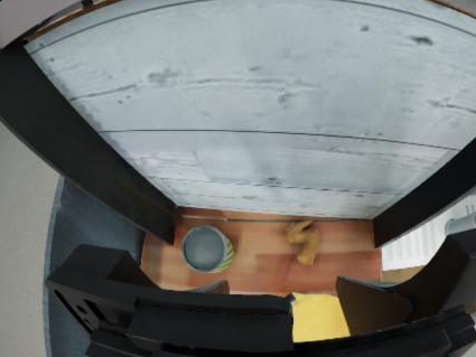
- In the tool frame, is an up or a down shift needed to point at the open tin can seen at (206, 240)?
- For pointing at the open tin can seen at (206, 240), the required vertical shift in gripper coordinates is down.
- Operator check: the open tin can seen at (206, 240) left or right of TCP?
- It's left for the open tin can seen at (206, 240).
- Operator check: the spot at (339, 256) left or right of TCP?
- It's right for the spot at (339, 256).
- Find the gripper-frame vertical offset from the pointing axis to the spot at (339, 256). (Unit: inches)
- For the arm to point straight at the spot at (339, 256), its up/down shift in the tool frame is 5.3 in down.
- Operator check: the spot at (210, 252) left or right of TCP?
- It's left for the spot at (210, 252).
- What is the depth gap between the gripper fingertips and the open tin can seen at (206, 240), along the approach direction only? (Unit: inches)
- 5.8 in or so.
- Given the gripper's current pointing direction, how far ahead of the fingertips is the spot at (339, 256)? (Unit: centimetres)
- It's 16.0 cm.
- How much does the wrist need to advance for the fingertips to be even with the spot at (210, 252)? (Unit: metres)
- 0.135 m from the fingertips.
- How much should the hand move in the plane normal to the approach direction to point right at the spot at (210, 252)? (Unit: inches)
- The sideways and vertical offset from the gripper's axis to the spot at (210, 252) is 3.6 in to the left and 3.9 in down.
